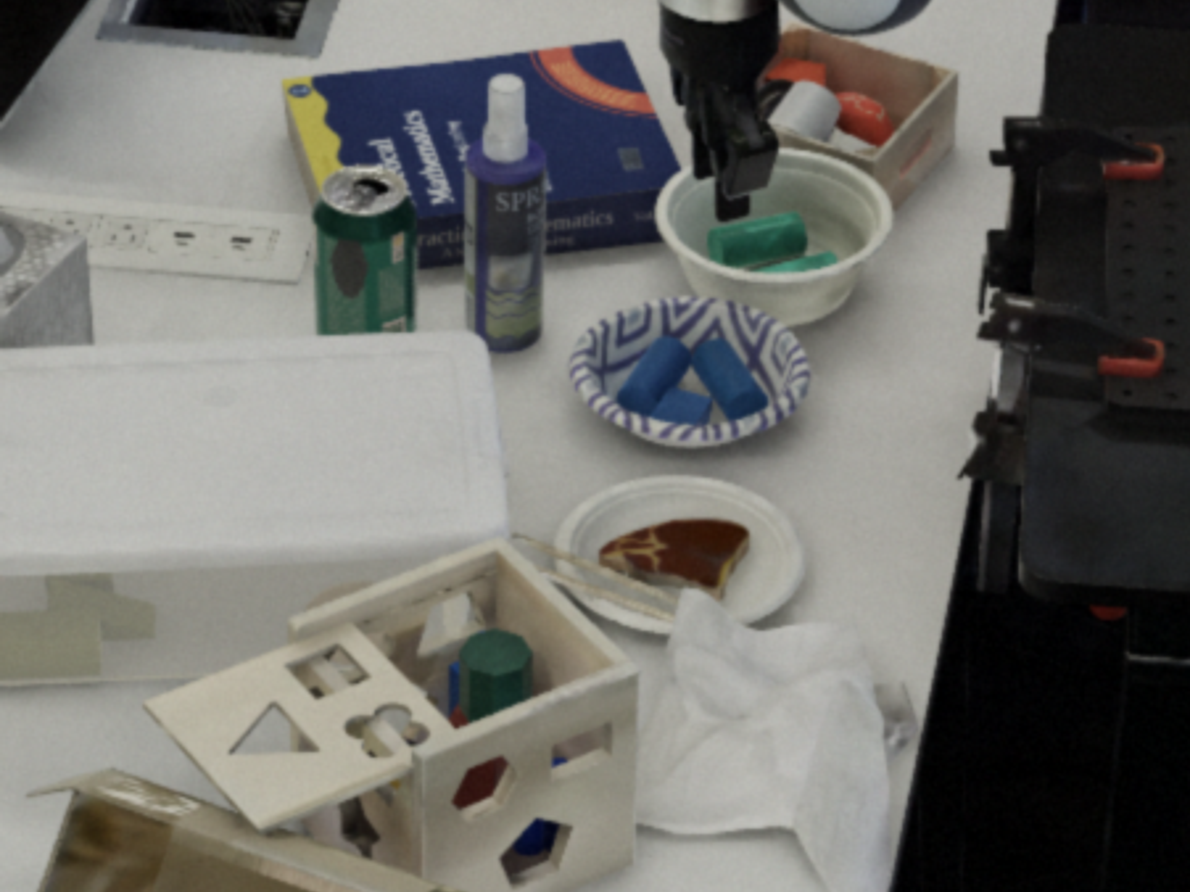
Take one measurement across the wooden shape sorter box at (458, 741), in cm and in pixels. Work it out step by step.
Real size ≈ 23.2 cm
Edge pixels: (255, 831), (635, 665)
Size in pixels = √((635 − 255)² + (831 − 665)²) = 415 px
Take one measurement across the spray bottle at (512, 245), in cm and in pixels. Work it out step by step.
Real size ≈ 5.0 cm
Edge pixels: (464, 245), (542, 245)
Size in pixels = 542 − 464 = 78 px
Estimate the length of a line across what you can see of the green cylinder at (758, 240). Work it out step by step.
Real size ≈ 6.4 cm
Edge pixels: (710, 251), (804, 231)
Size in pixels = √((804 − 710)² + (251 − 231)²) = 96 px
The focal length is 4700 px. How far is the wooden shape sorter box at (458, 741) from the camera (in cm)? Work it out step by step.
Depth = focal length × real size ÷ size in pixels = 4700 × 23.2 ÷ 415 = 262.7 cm
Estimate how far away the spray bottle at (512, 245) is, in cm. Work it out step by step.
Depth = focal length × real size ÷ size in pixels = 4700 × 5.0 ÷ 78 = 301.3 cm
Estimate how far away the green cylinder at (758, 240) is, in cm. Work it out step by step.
Depth = focal length × real size ÷ size in pixels = 4700 × 6.4 ÷ 96 = 313.3 cm
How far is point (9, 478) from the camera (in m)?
2.693
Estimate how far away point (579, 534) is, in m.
2.845
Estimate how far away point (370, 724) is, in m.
2.524
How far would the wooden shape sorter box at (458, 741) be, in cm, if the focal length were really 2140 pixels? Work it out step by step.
Depth = focal length × real size ÷ size in pixels = 2140 × 23.2 ÷ 415 = 119.6 cm
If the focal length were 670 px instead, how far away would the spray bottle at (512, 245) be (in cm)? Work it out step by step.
Depth = focal length × real size ÷ size in pixels = 670 × 5.0 ÷ 78 = 42.9 cm
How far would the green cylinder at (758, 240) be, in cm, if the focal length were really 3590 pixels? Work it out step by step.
Depth = focal length × real size ÷ size in pixels = 3590 × 6.4 ÷ 96 = 239.3 cm
